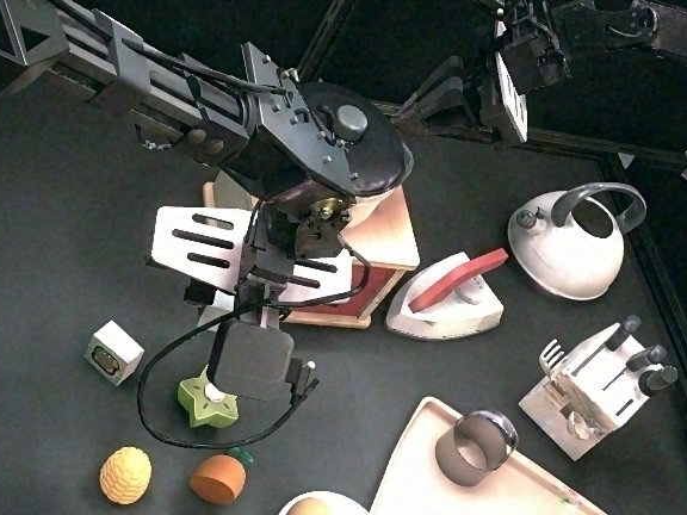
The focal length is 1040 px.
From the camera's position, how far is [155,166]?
0.984m

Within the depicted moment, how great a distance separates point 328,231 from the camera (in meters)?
0.655

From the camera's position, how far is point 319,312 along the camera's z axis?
0.948m

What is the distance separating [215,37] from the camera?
1031mm

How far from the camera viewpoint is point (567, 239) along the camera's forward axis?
3.535ft

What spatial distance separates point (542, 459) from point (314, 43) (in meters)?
0.464

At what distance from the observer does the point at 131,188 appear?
956mm

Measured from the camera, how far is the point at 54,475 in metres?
0.770

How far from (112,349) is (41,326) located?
71mm

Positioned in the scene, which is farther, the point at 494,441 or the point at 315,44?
the point at 315,44

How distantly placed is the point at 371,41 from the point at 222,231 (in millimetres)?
413

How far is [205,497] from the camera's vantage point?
80.6cm

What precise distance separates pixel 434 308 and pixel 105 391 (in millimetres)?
328

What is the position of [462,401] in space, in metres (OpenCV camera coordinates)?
(0.111, 0.135, 0.977)

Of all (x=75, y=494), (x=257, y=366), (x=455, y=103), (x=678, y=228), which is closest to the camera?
(x=257, y=366)

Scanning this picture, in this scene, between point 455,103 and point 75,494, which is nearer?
point 75,494

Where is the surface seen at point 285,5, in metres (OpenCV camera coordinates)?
(-0.056, -0.245, 1.013)

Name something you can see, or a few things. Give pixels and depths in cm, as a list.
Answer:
- white kettle [568, 230]: 107.9 cm
- toy carrot [212, 472]: 78.3 cm
- toy spoon [582, 430]: 93.5 cm
- grey cylinder [482, 428]: 93.5 cm
